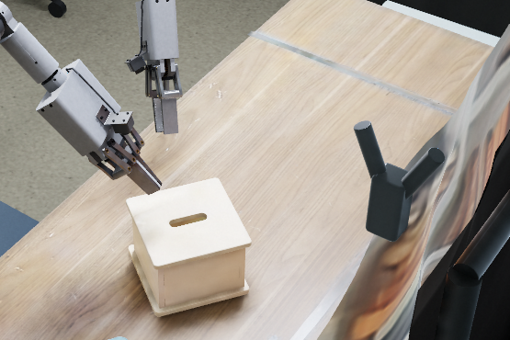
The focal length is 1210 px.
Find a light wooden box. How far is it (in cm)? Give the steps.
Position in the image: (168, 275)
Edge pixels: (174, 187), (205, 304)
Apparent size = √((205 - 174)² + (304 - 187)²) = 121 px
Actual size ≈ 18.4 cm
Depth = focal length · actual size / apparent size = 1210 · 18.4 / 121 = 184.0 cm
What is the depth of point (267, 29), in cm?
232.1
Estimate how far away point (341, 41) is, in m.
2.287
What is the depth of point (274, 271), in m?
1.861
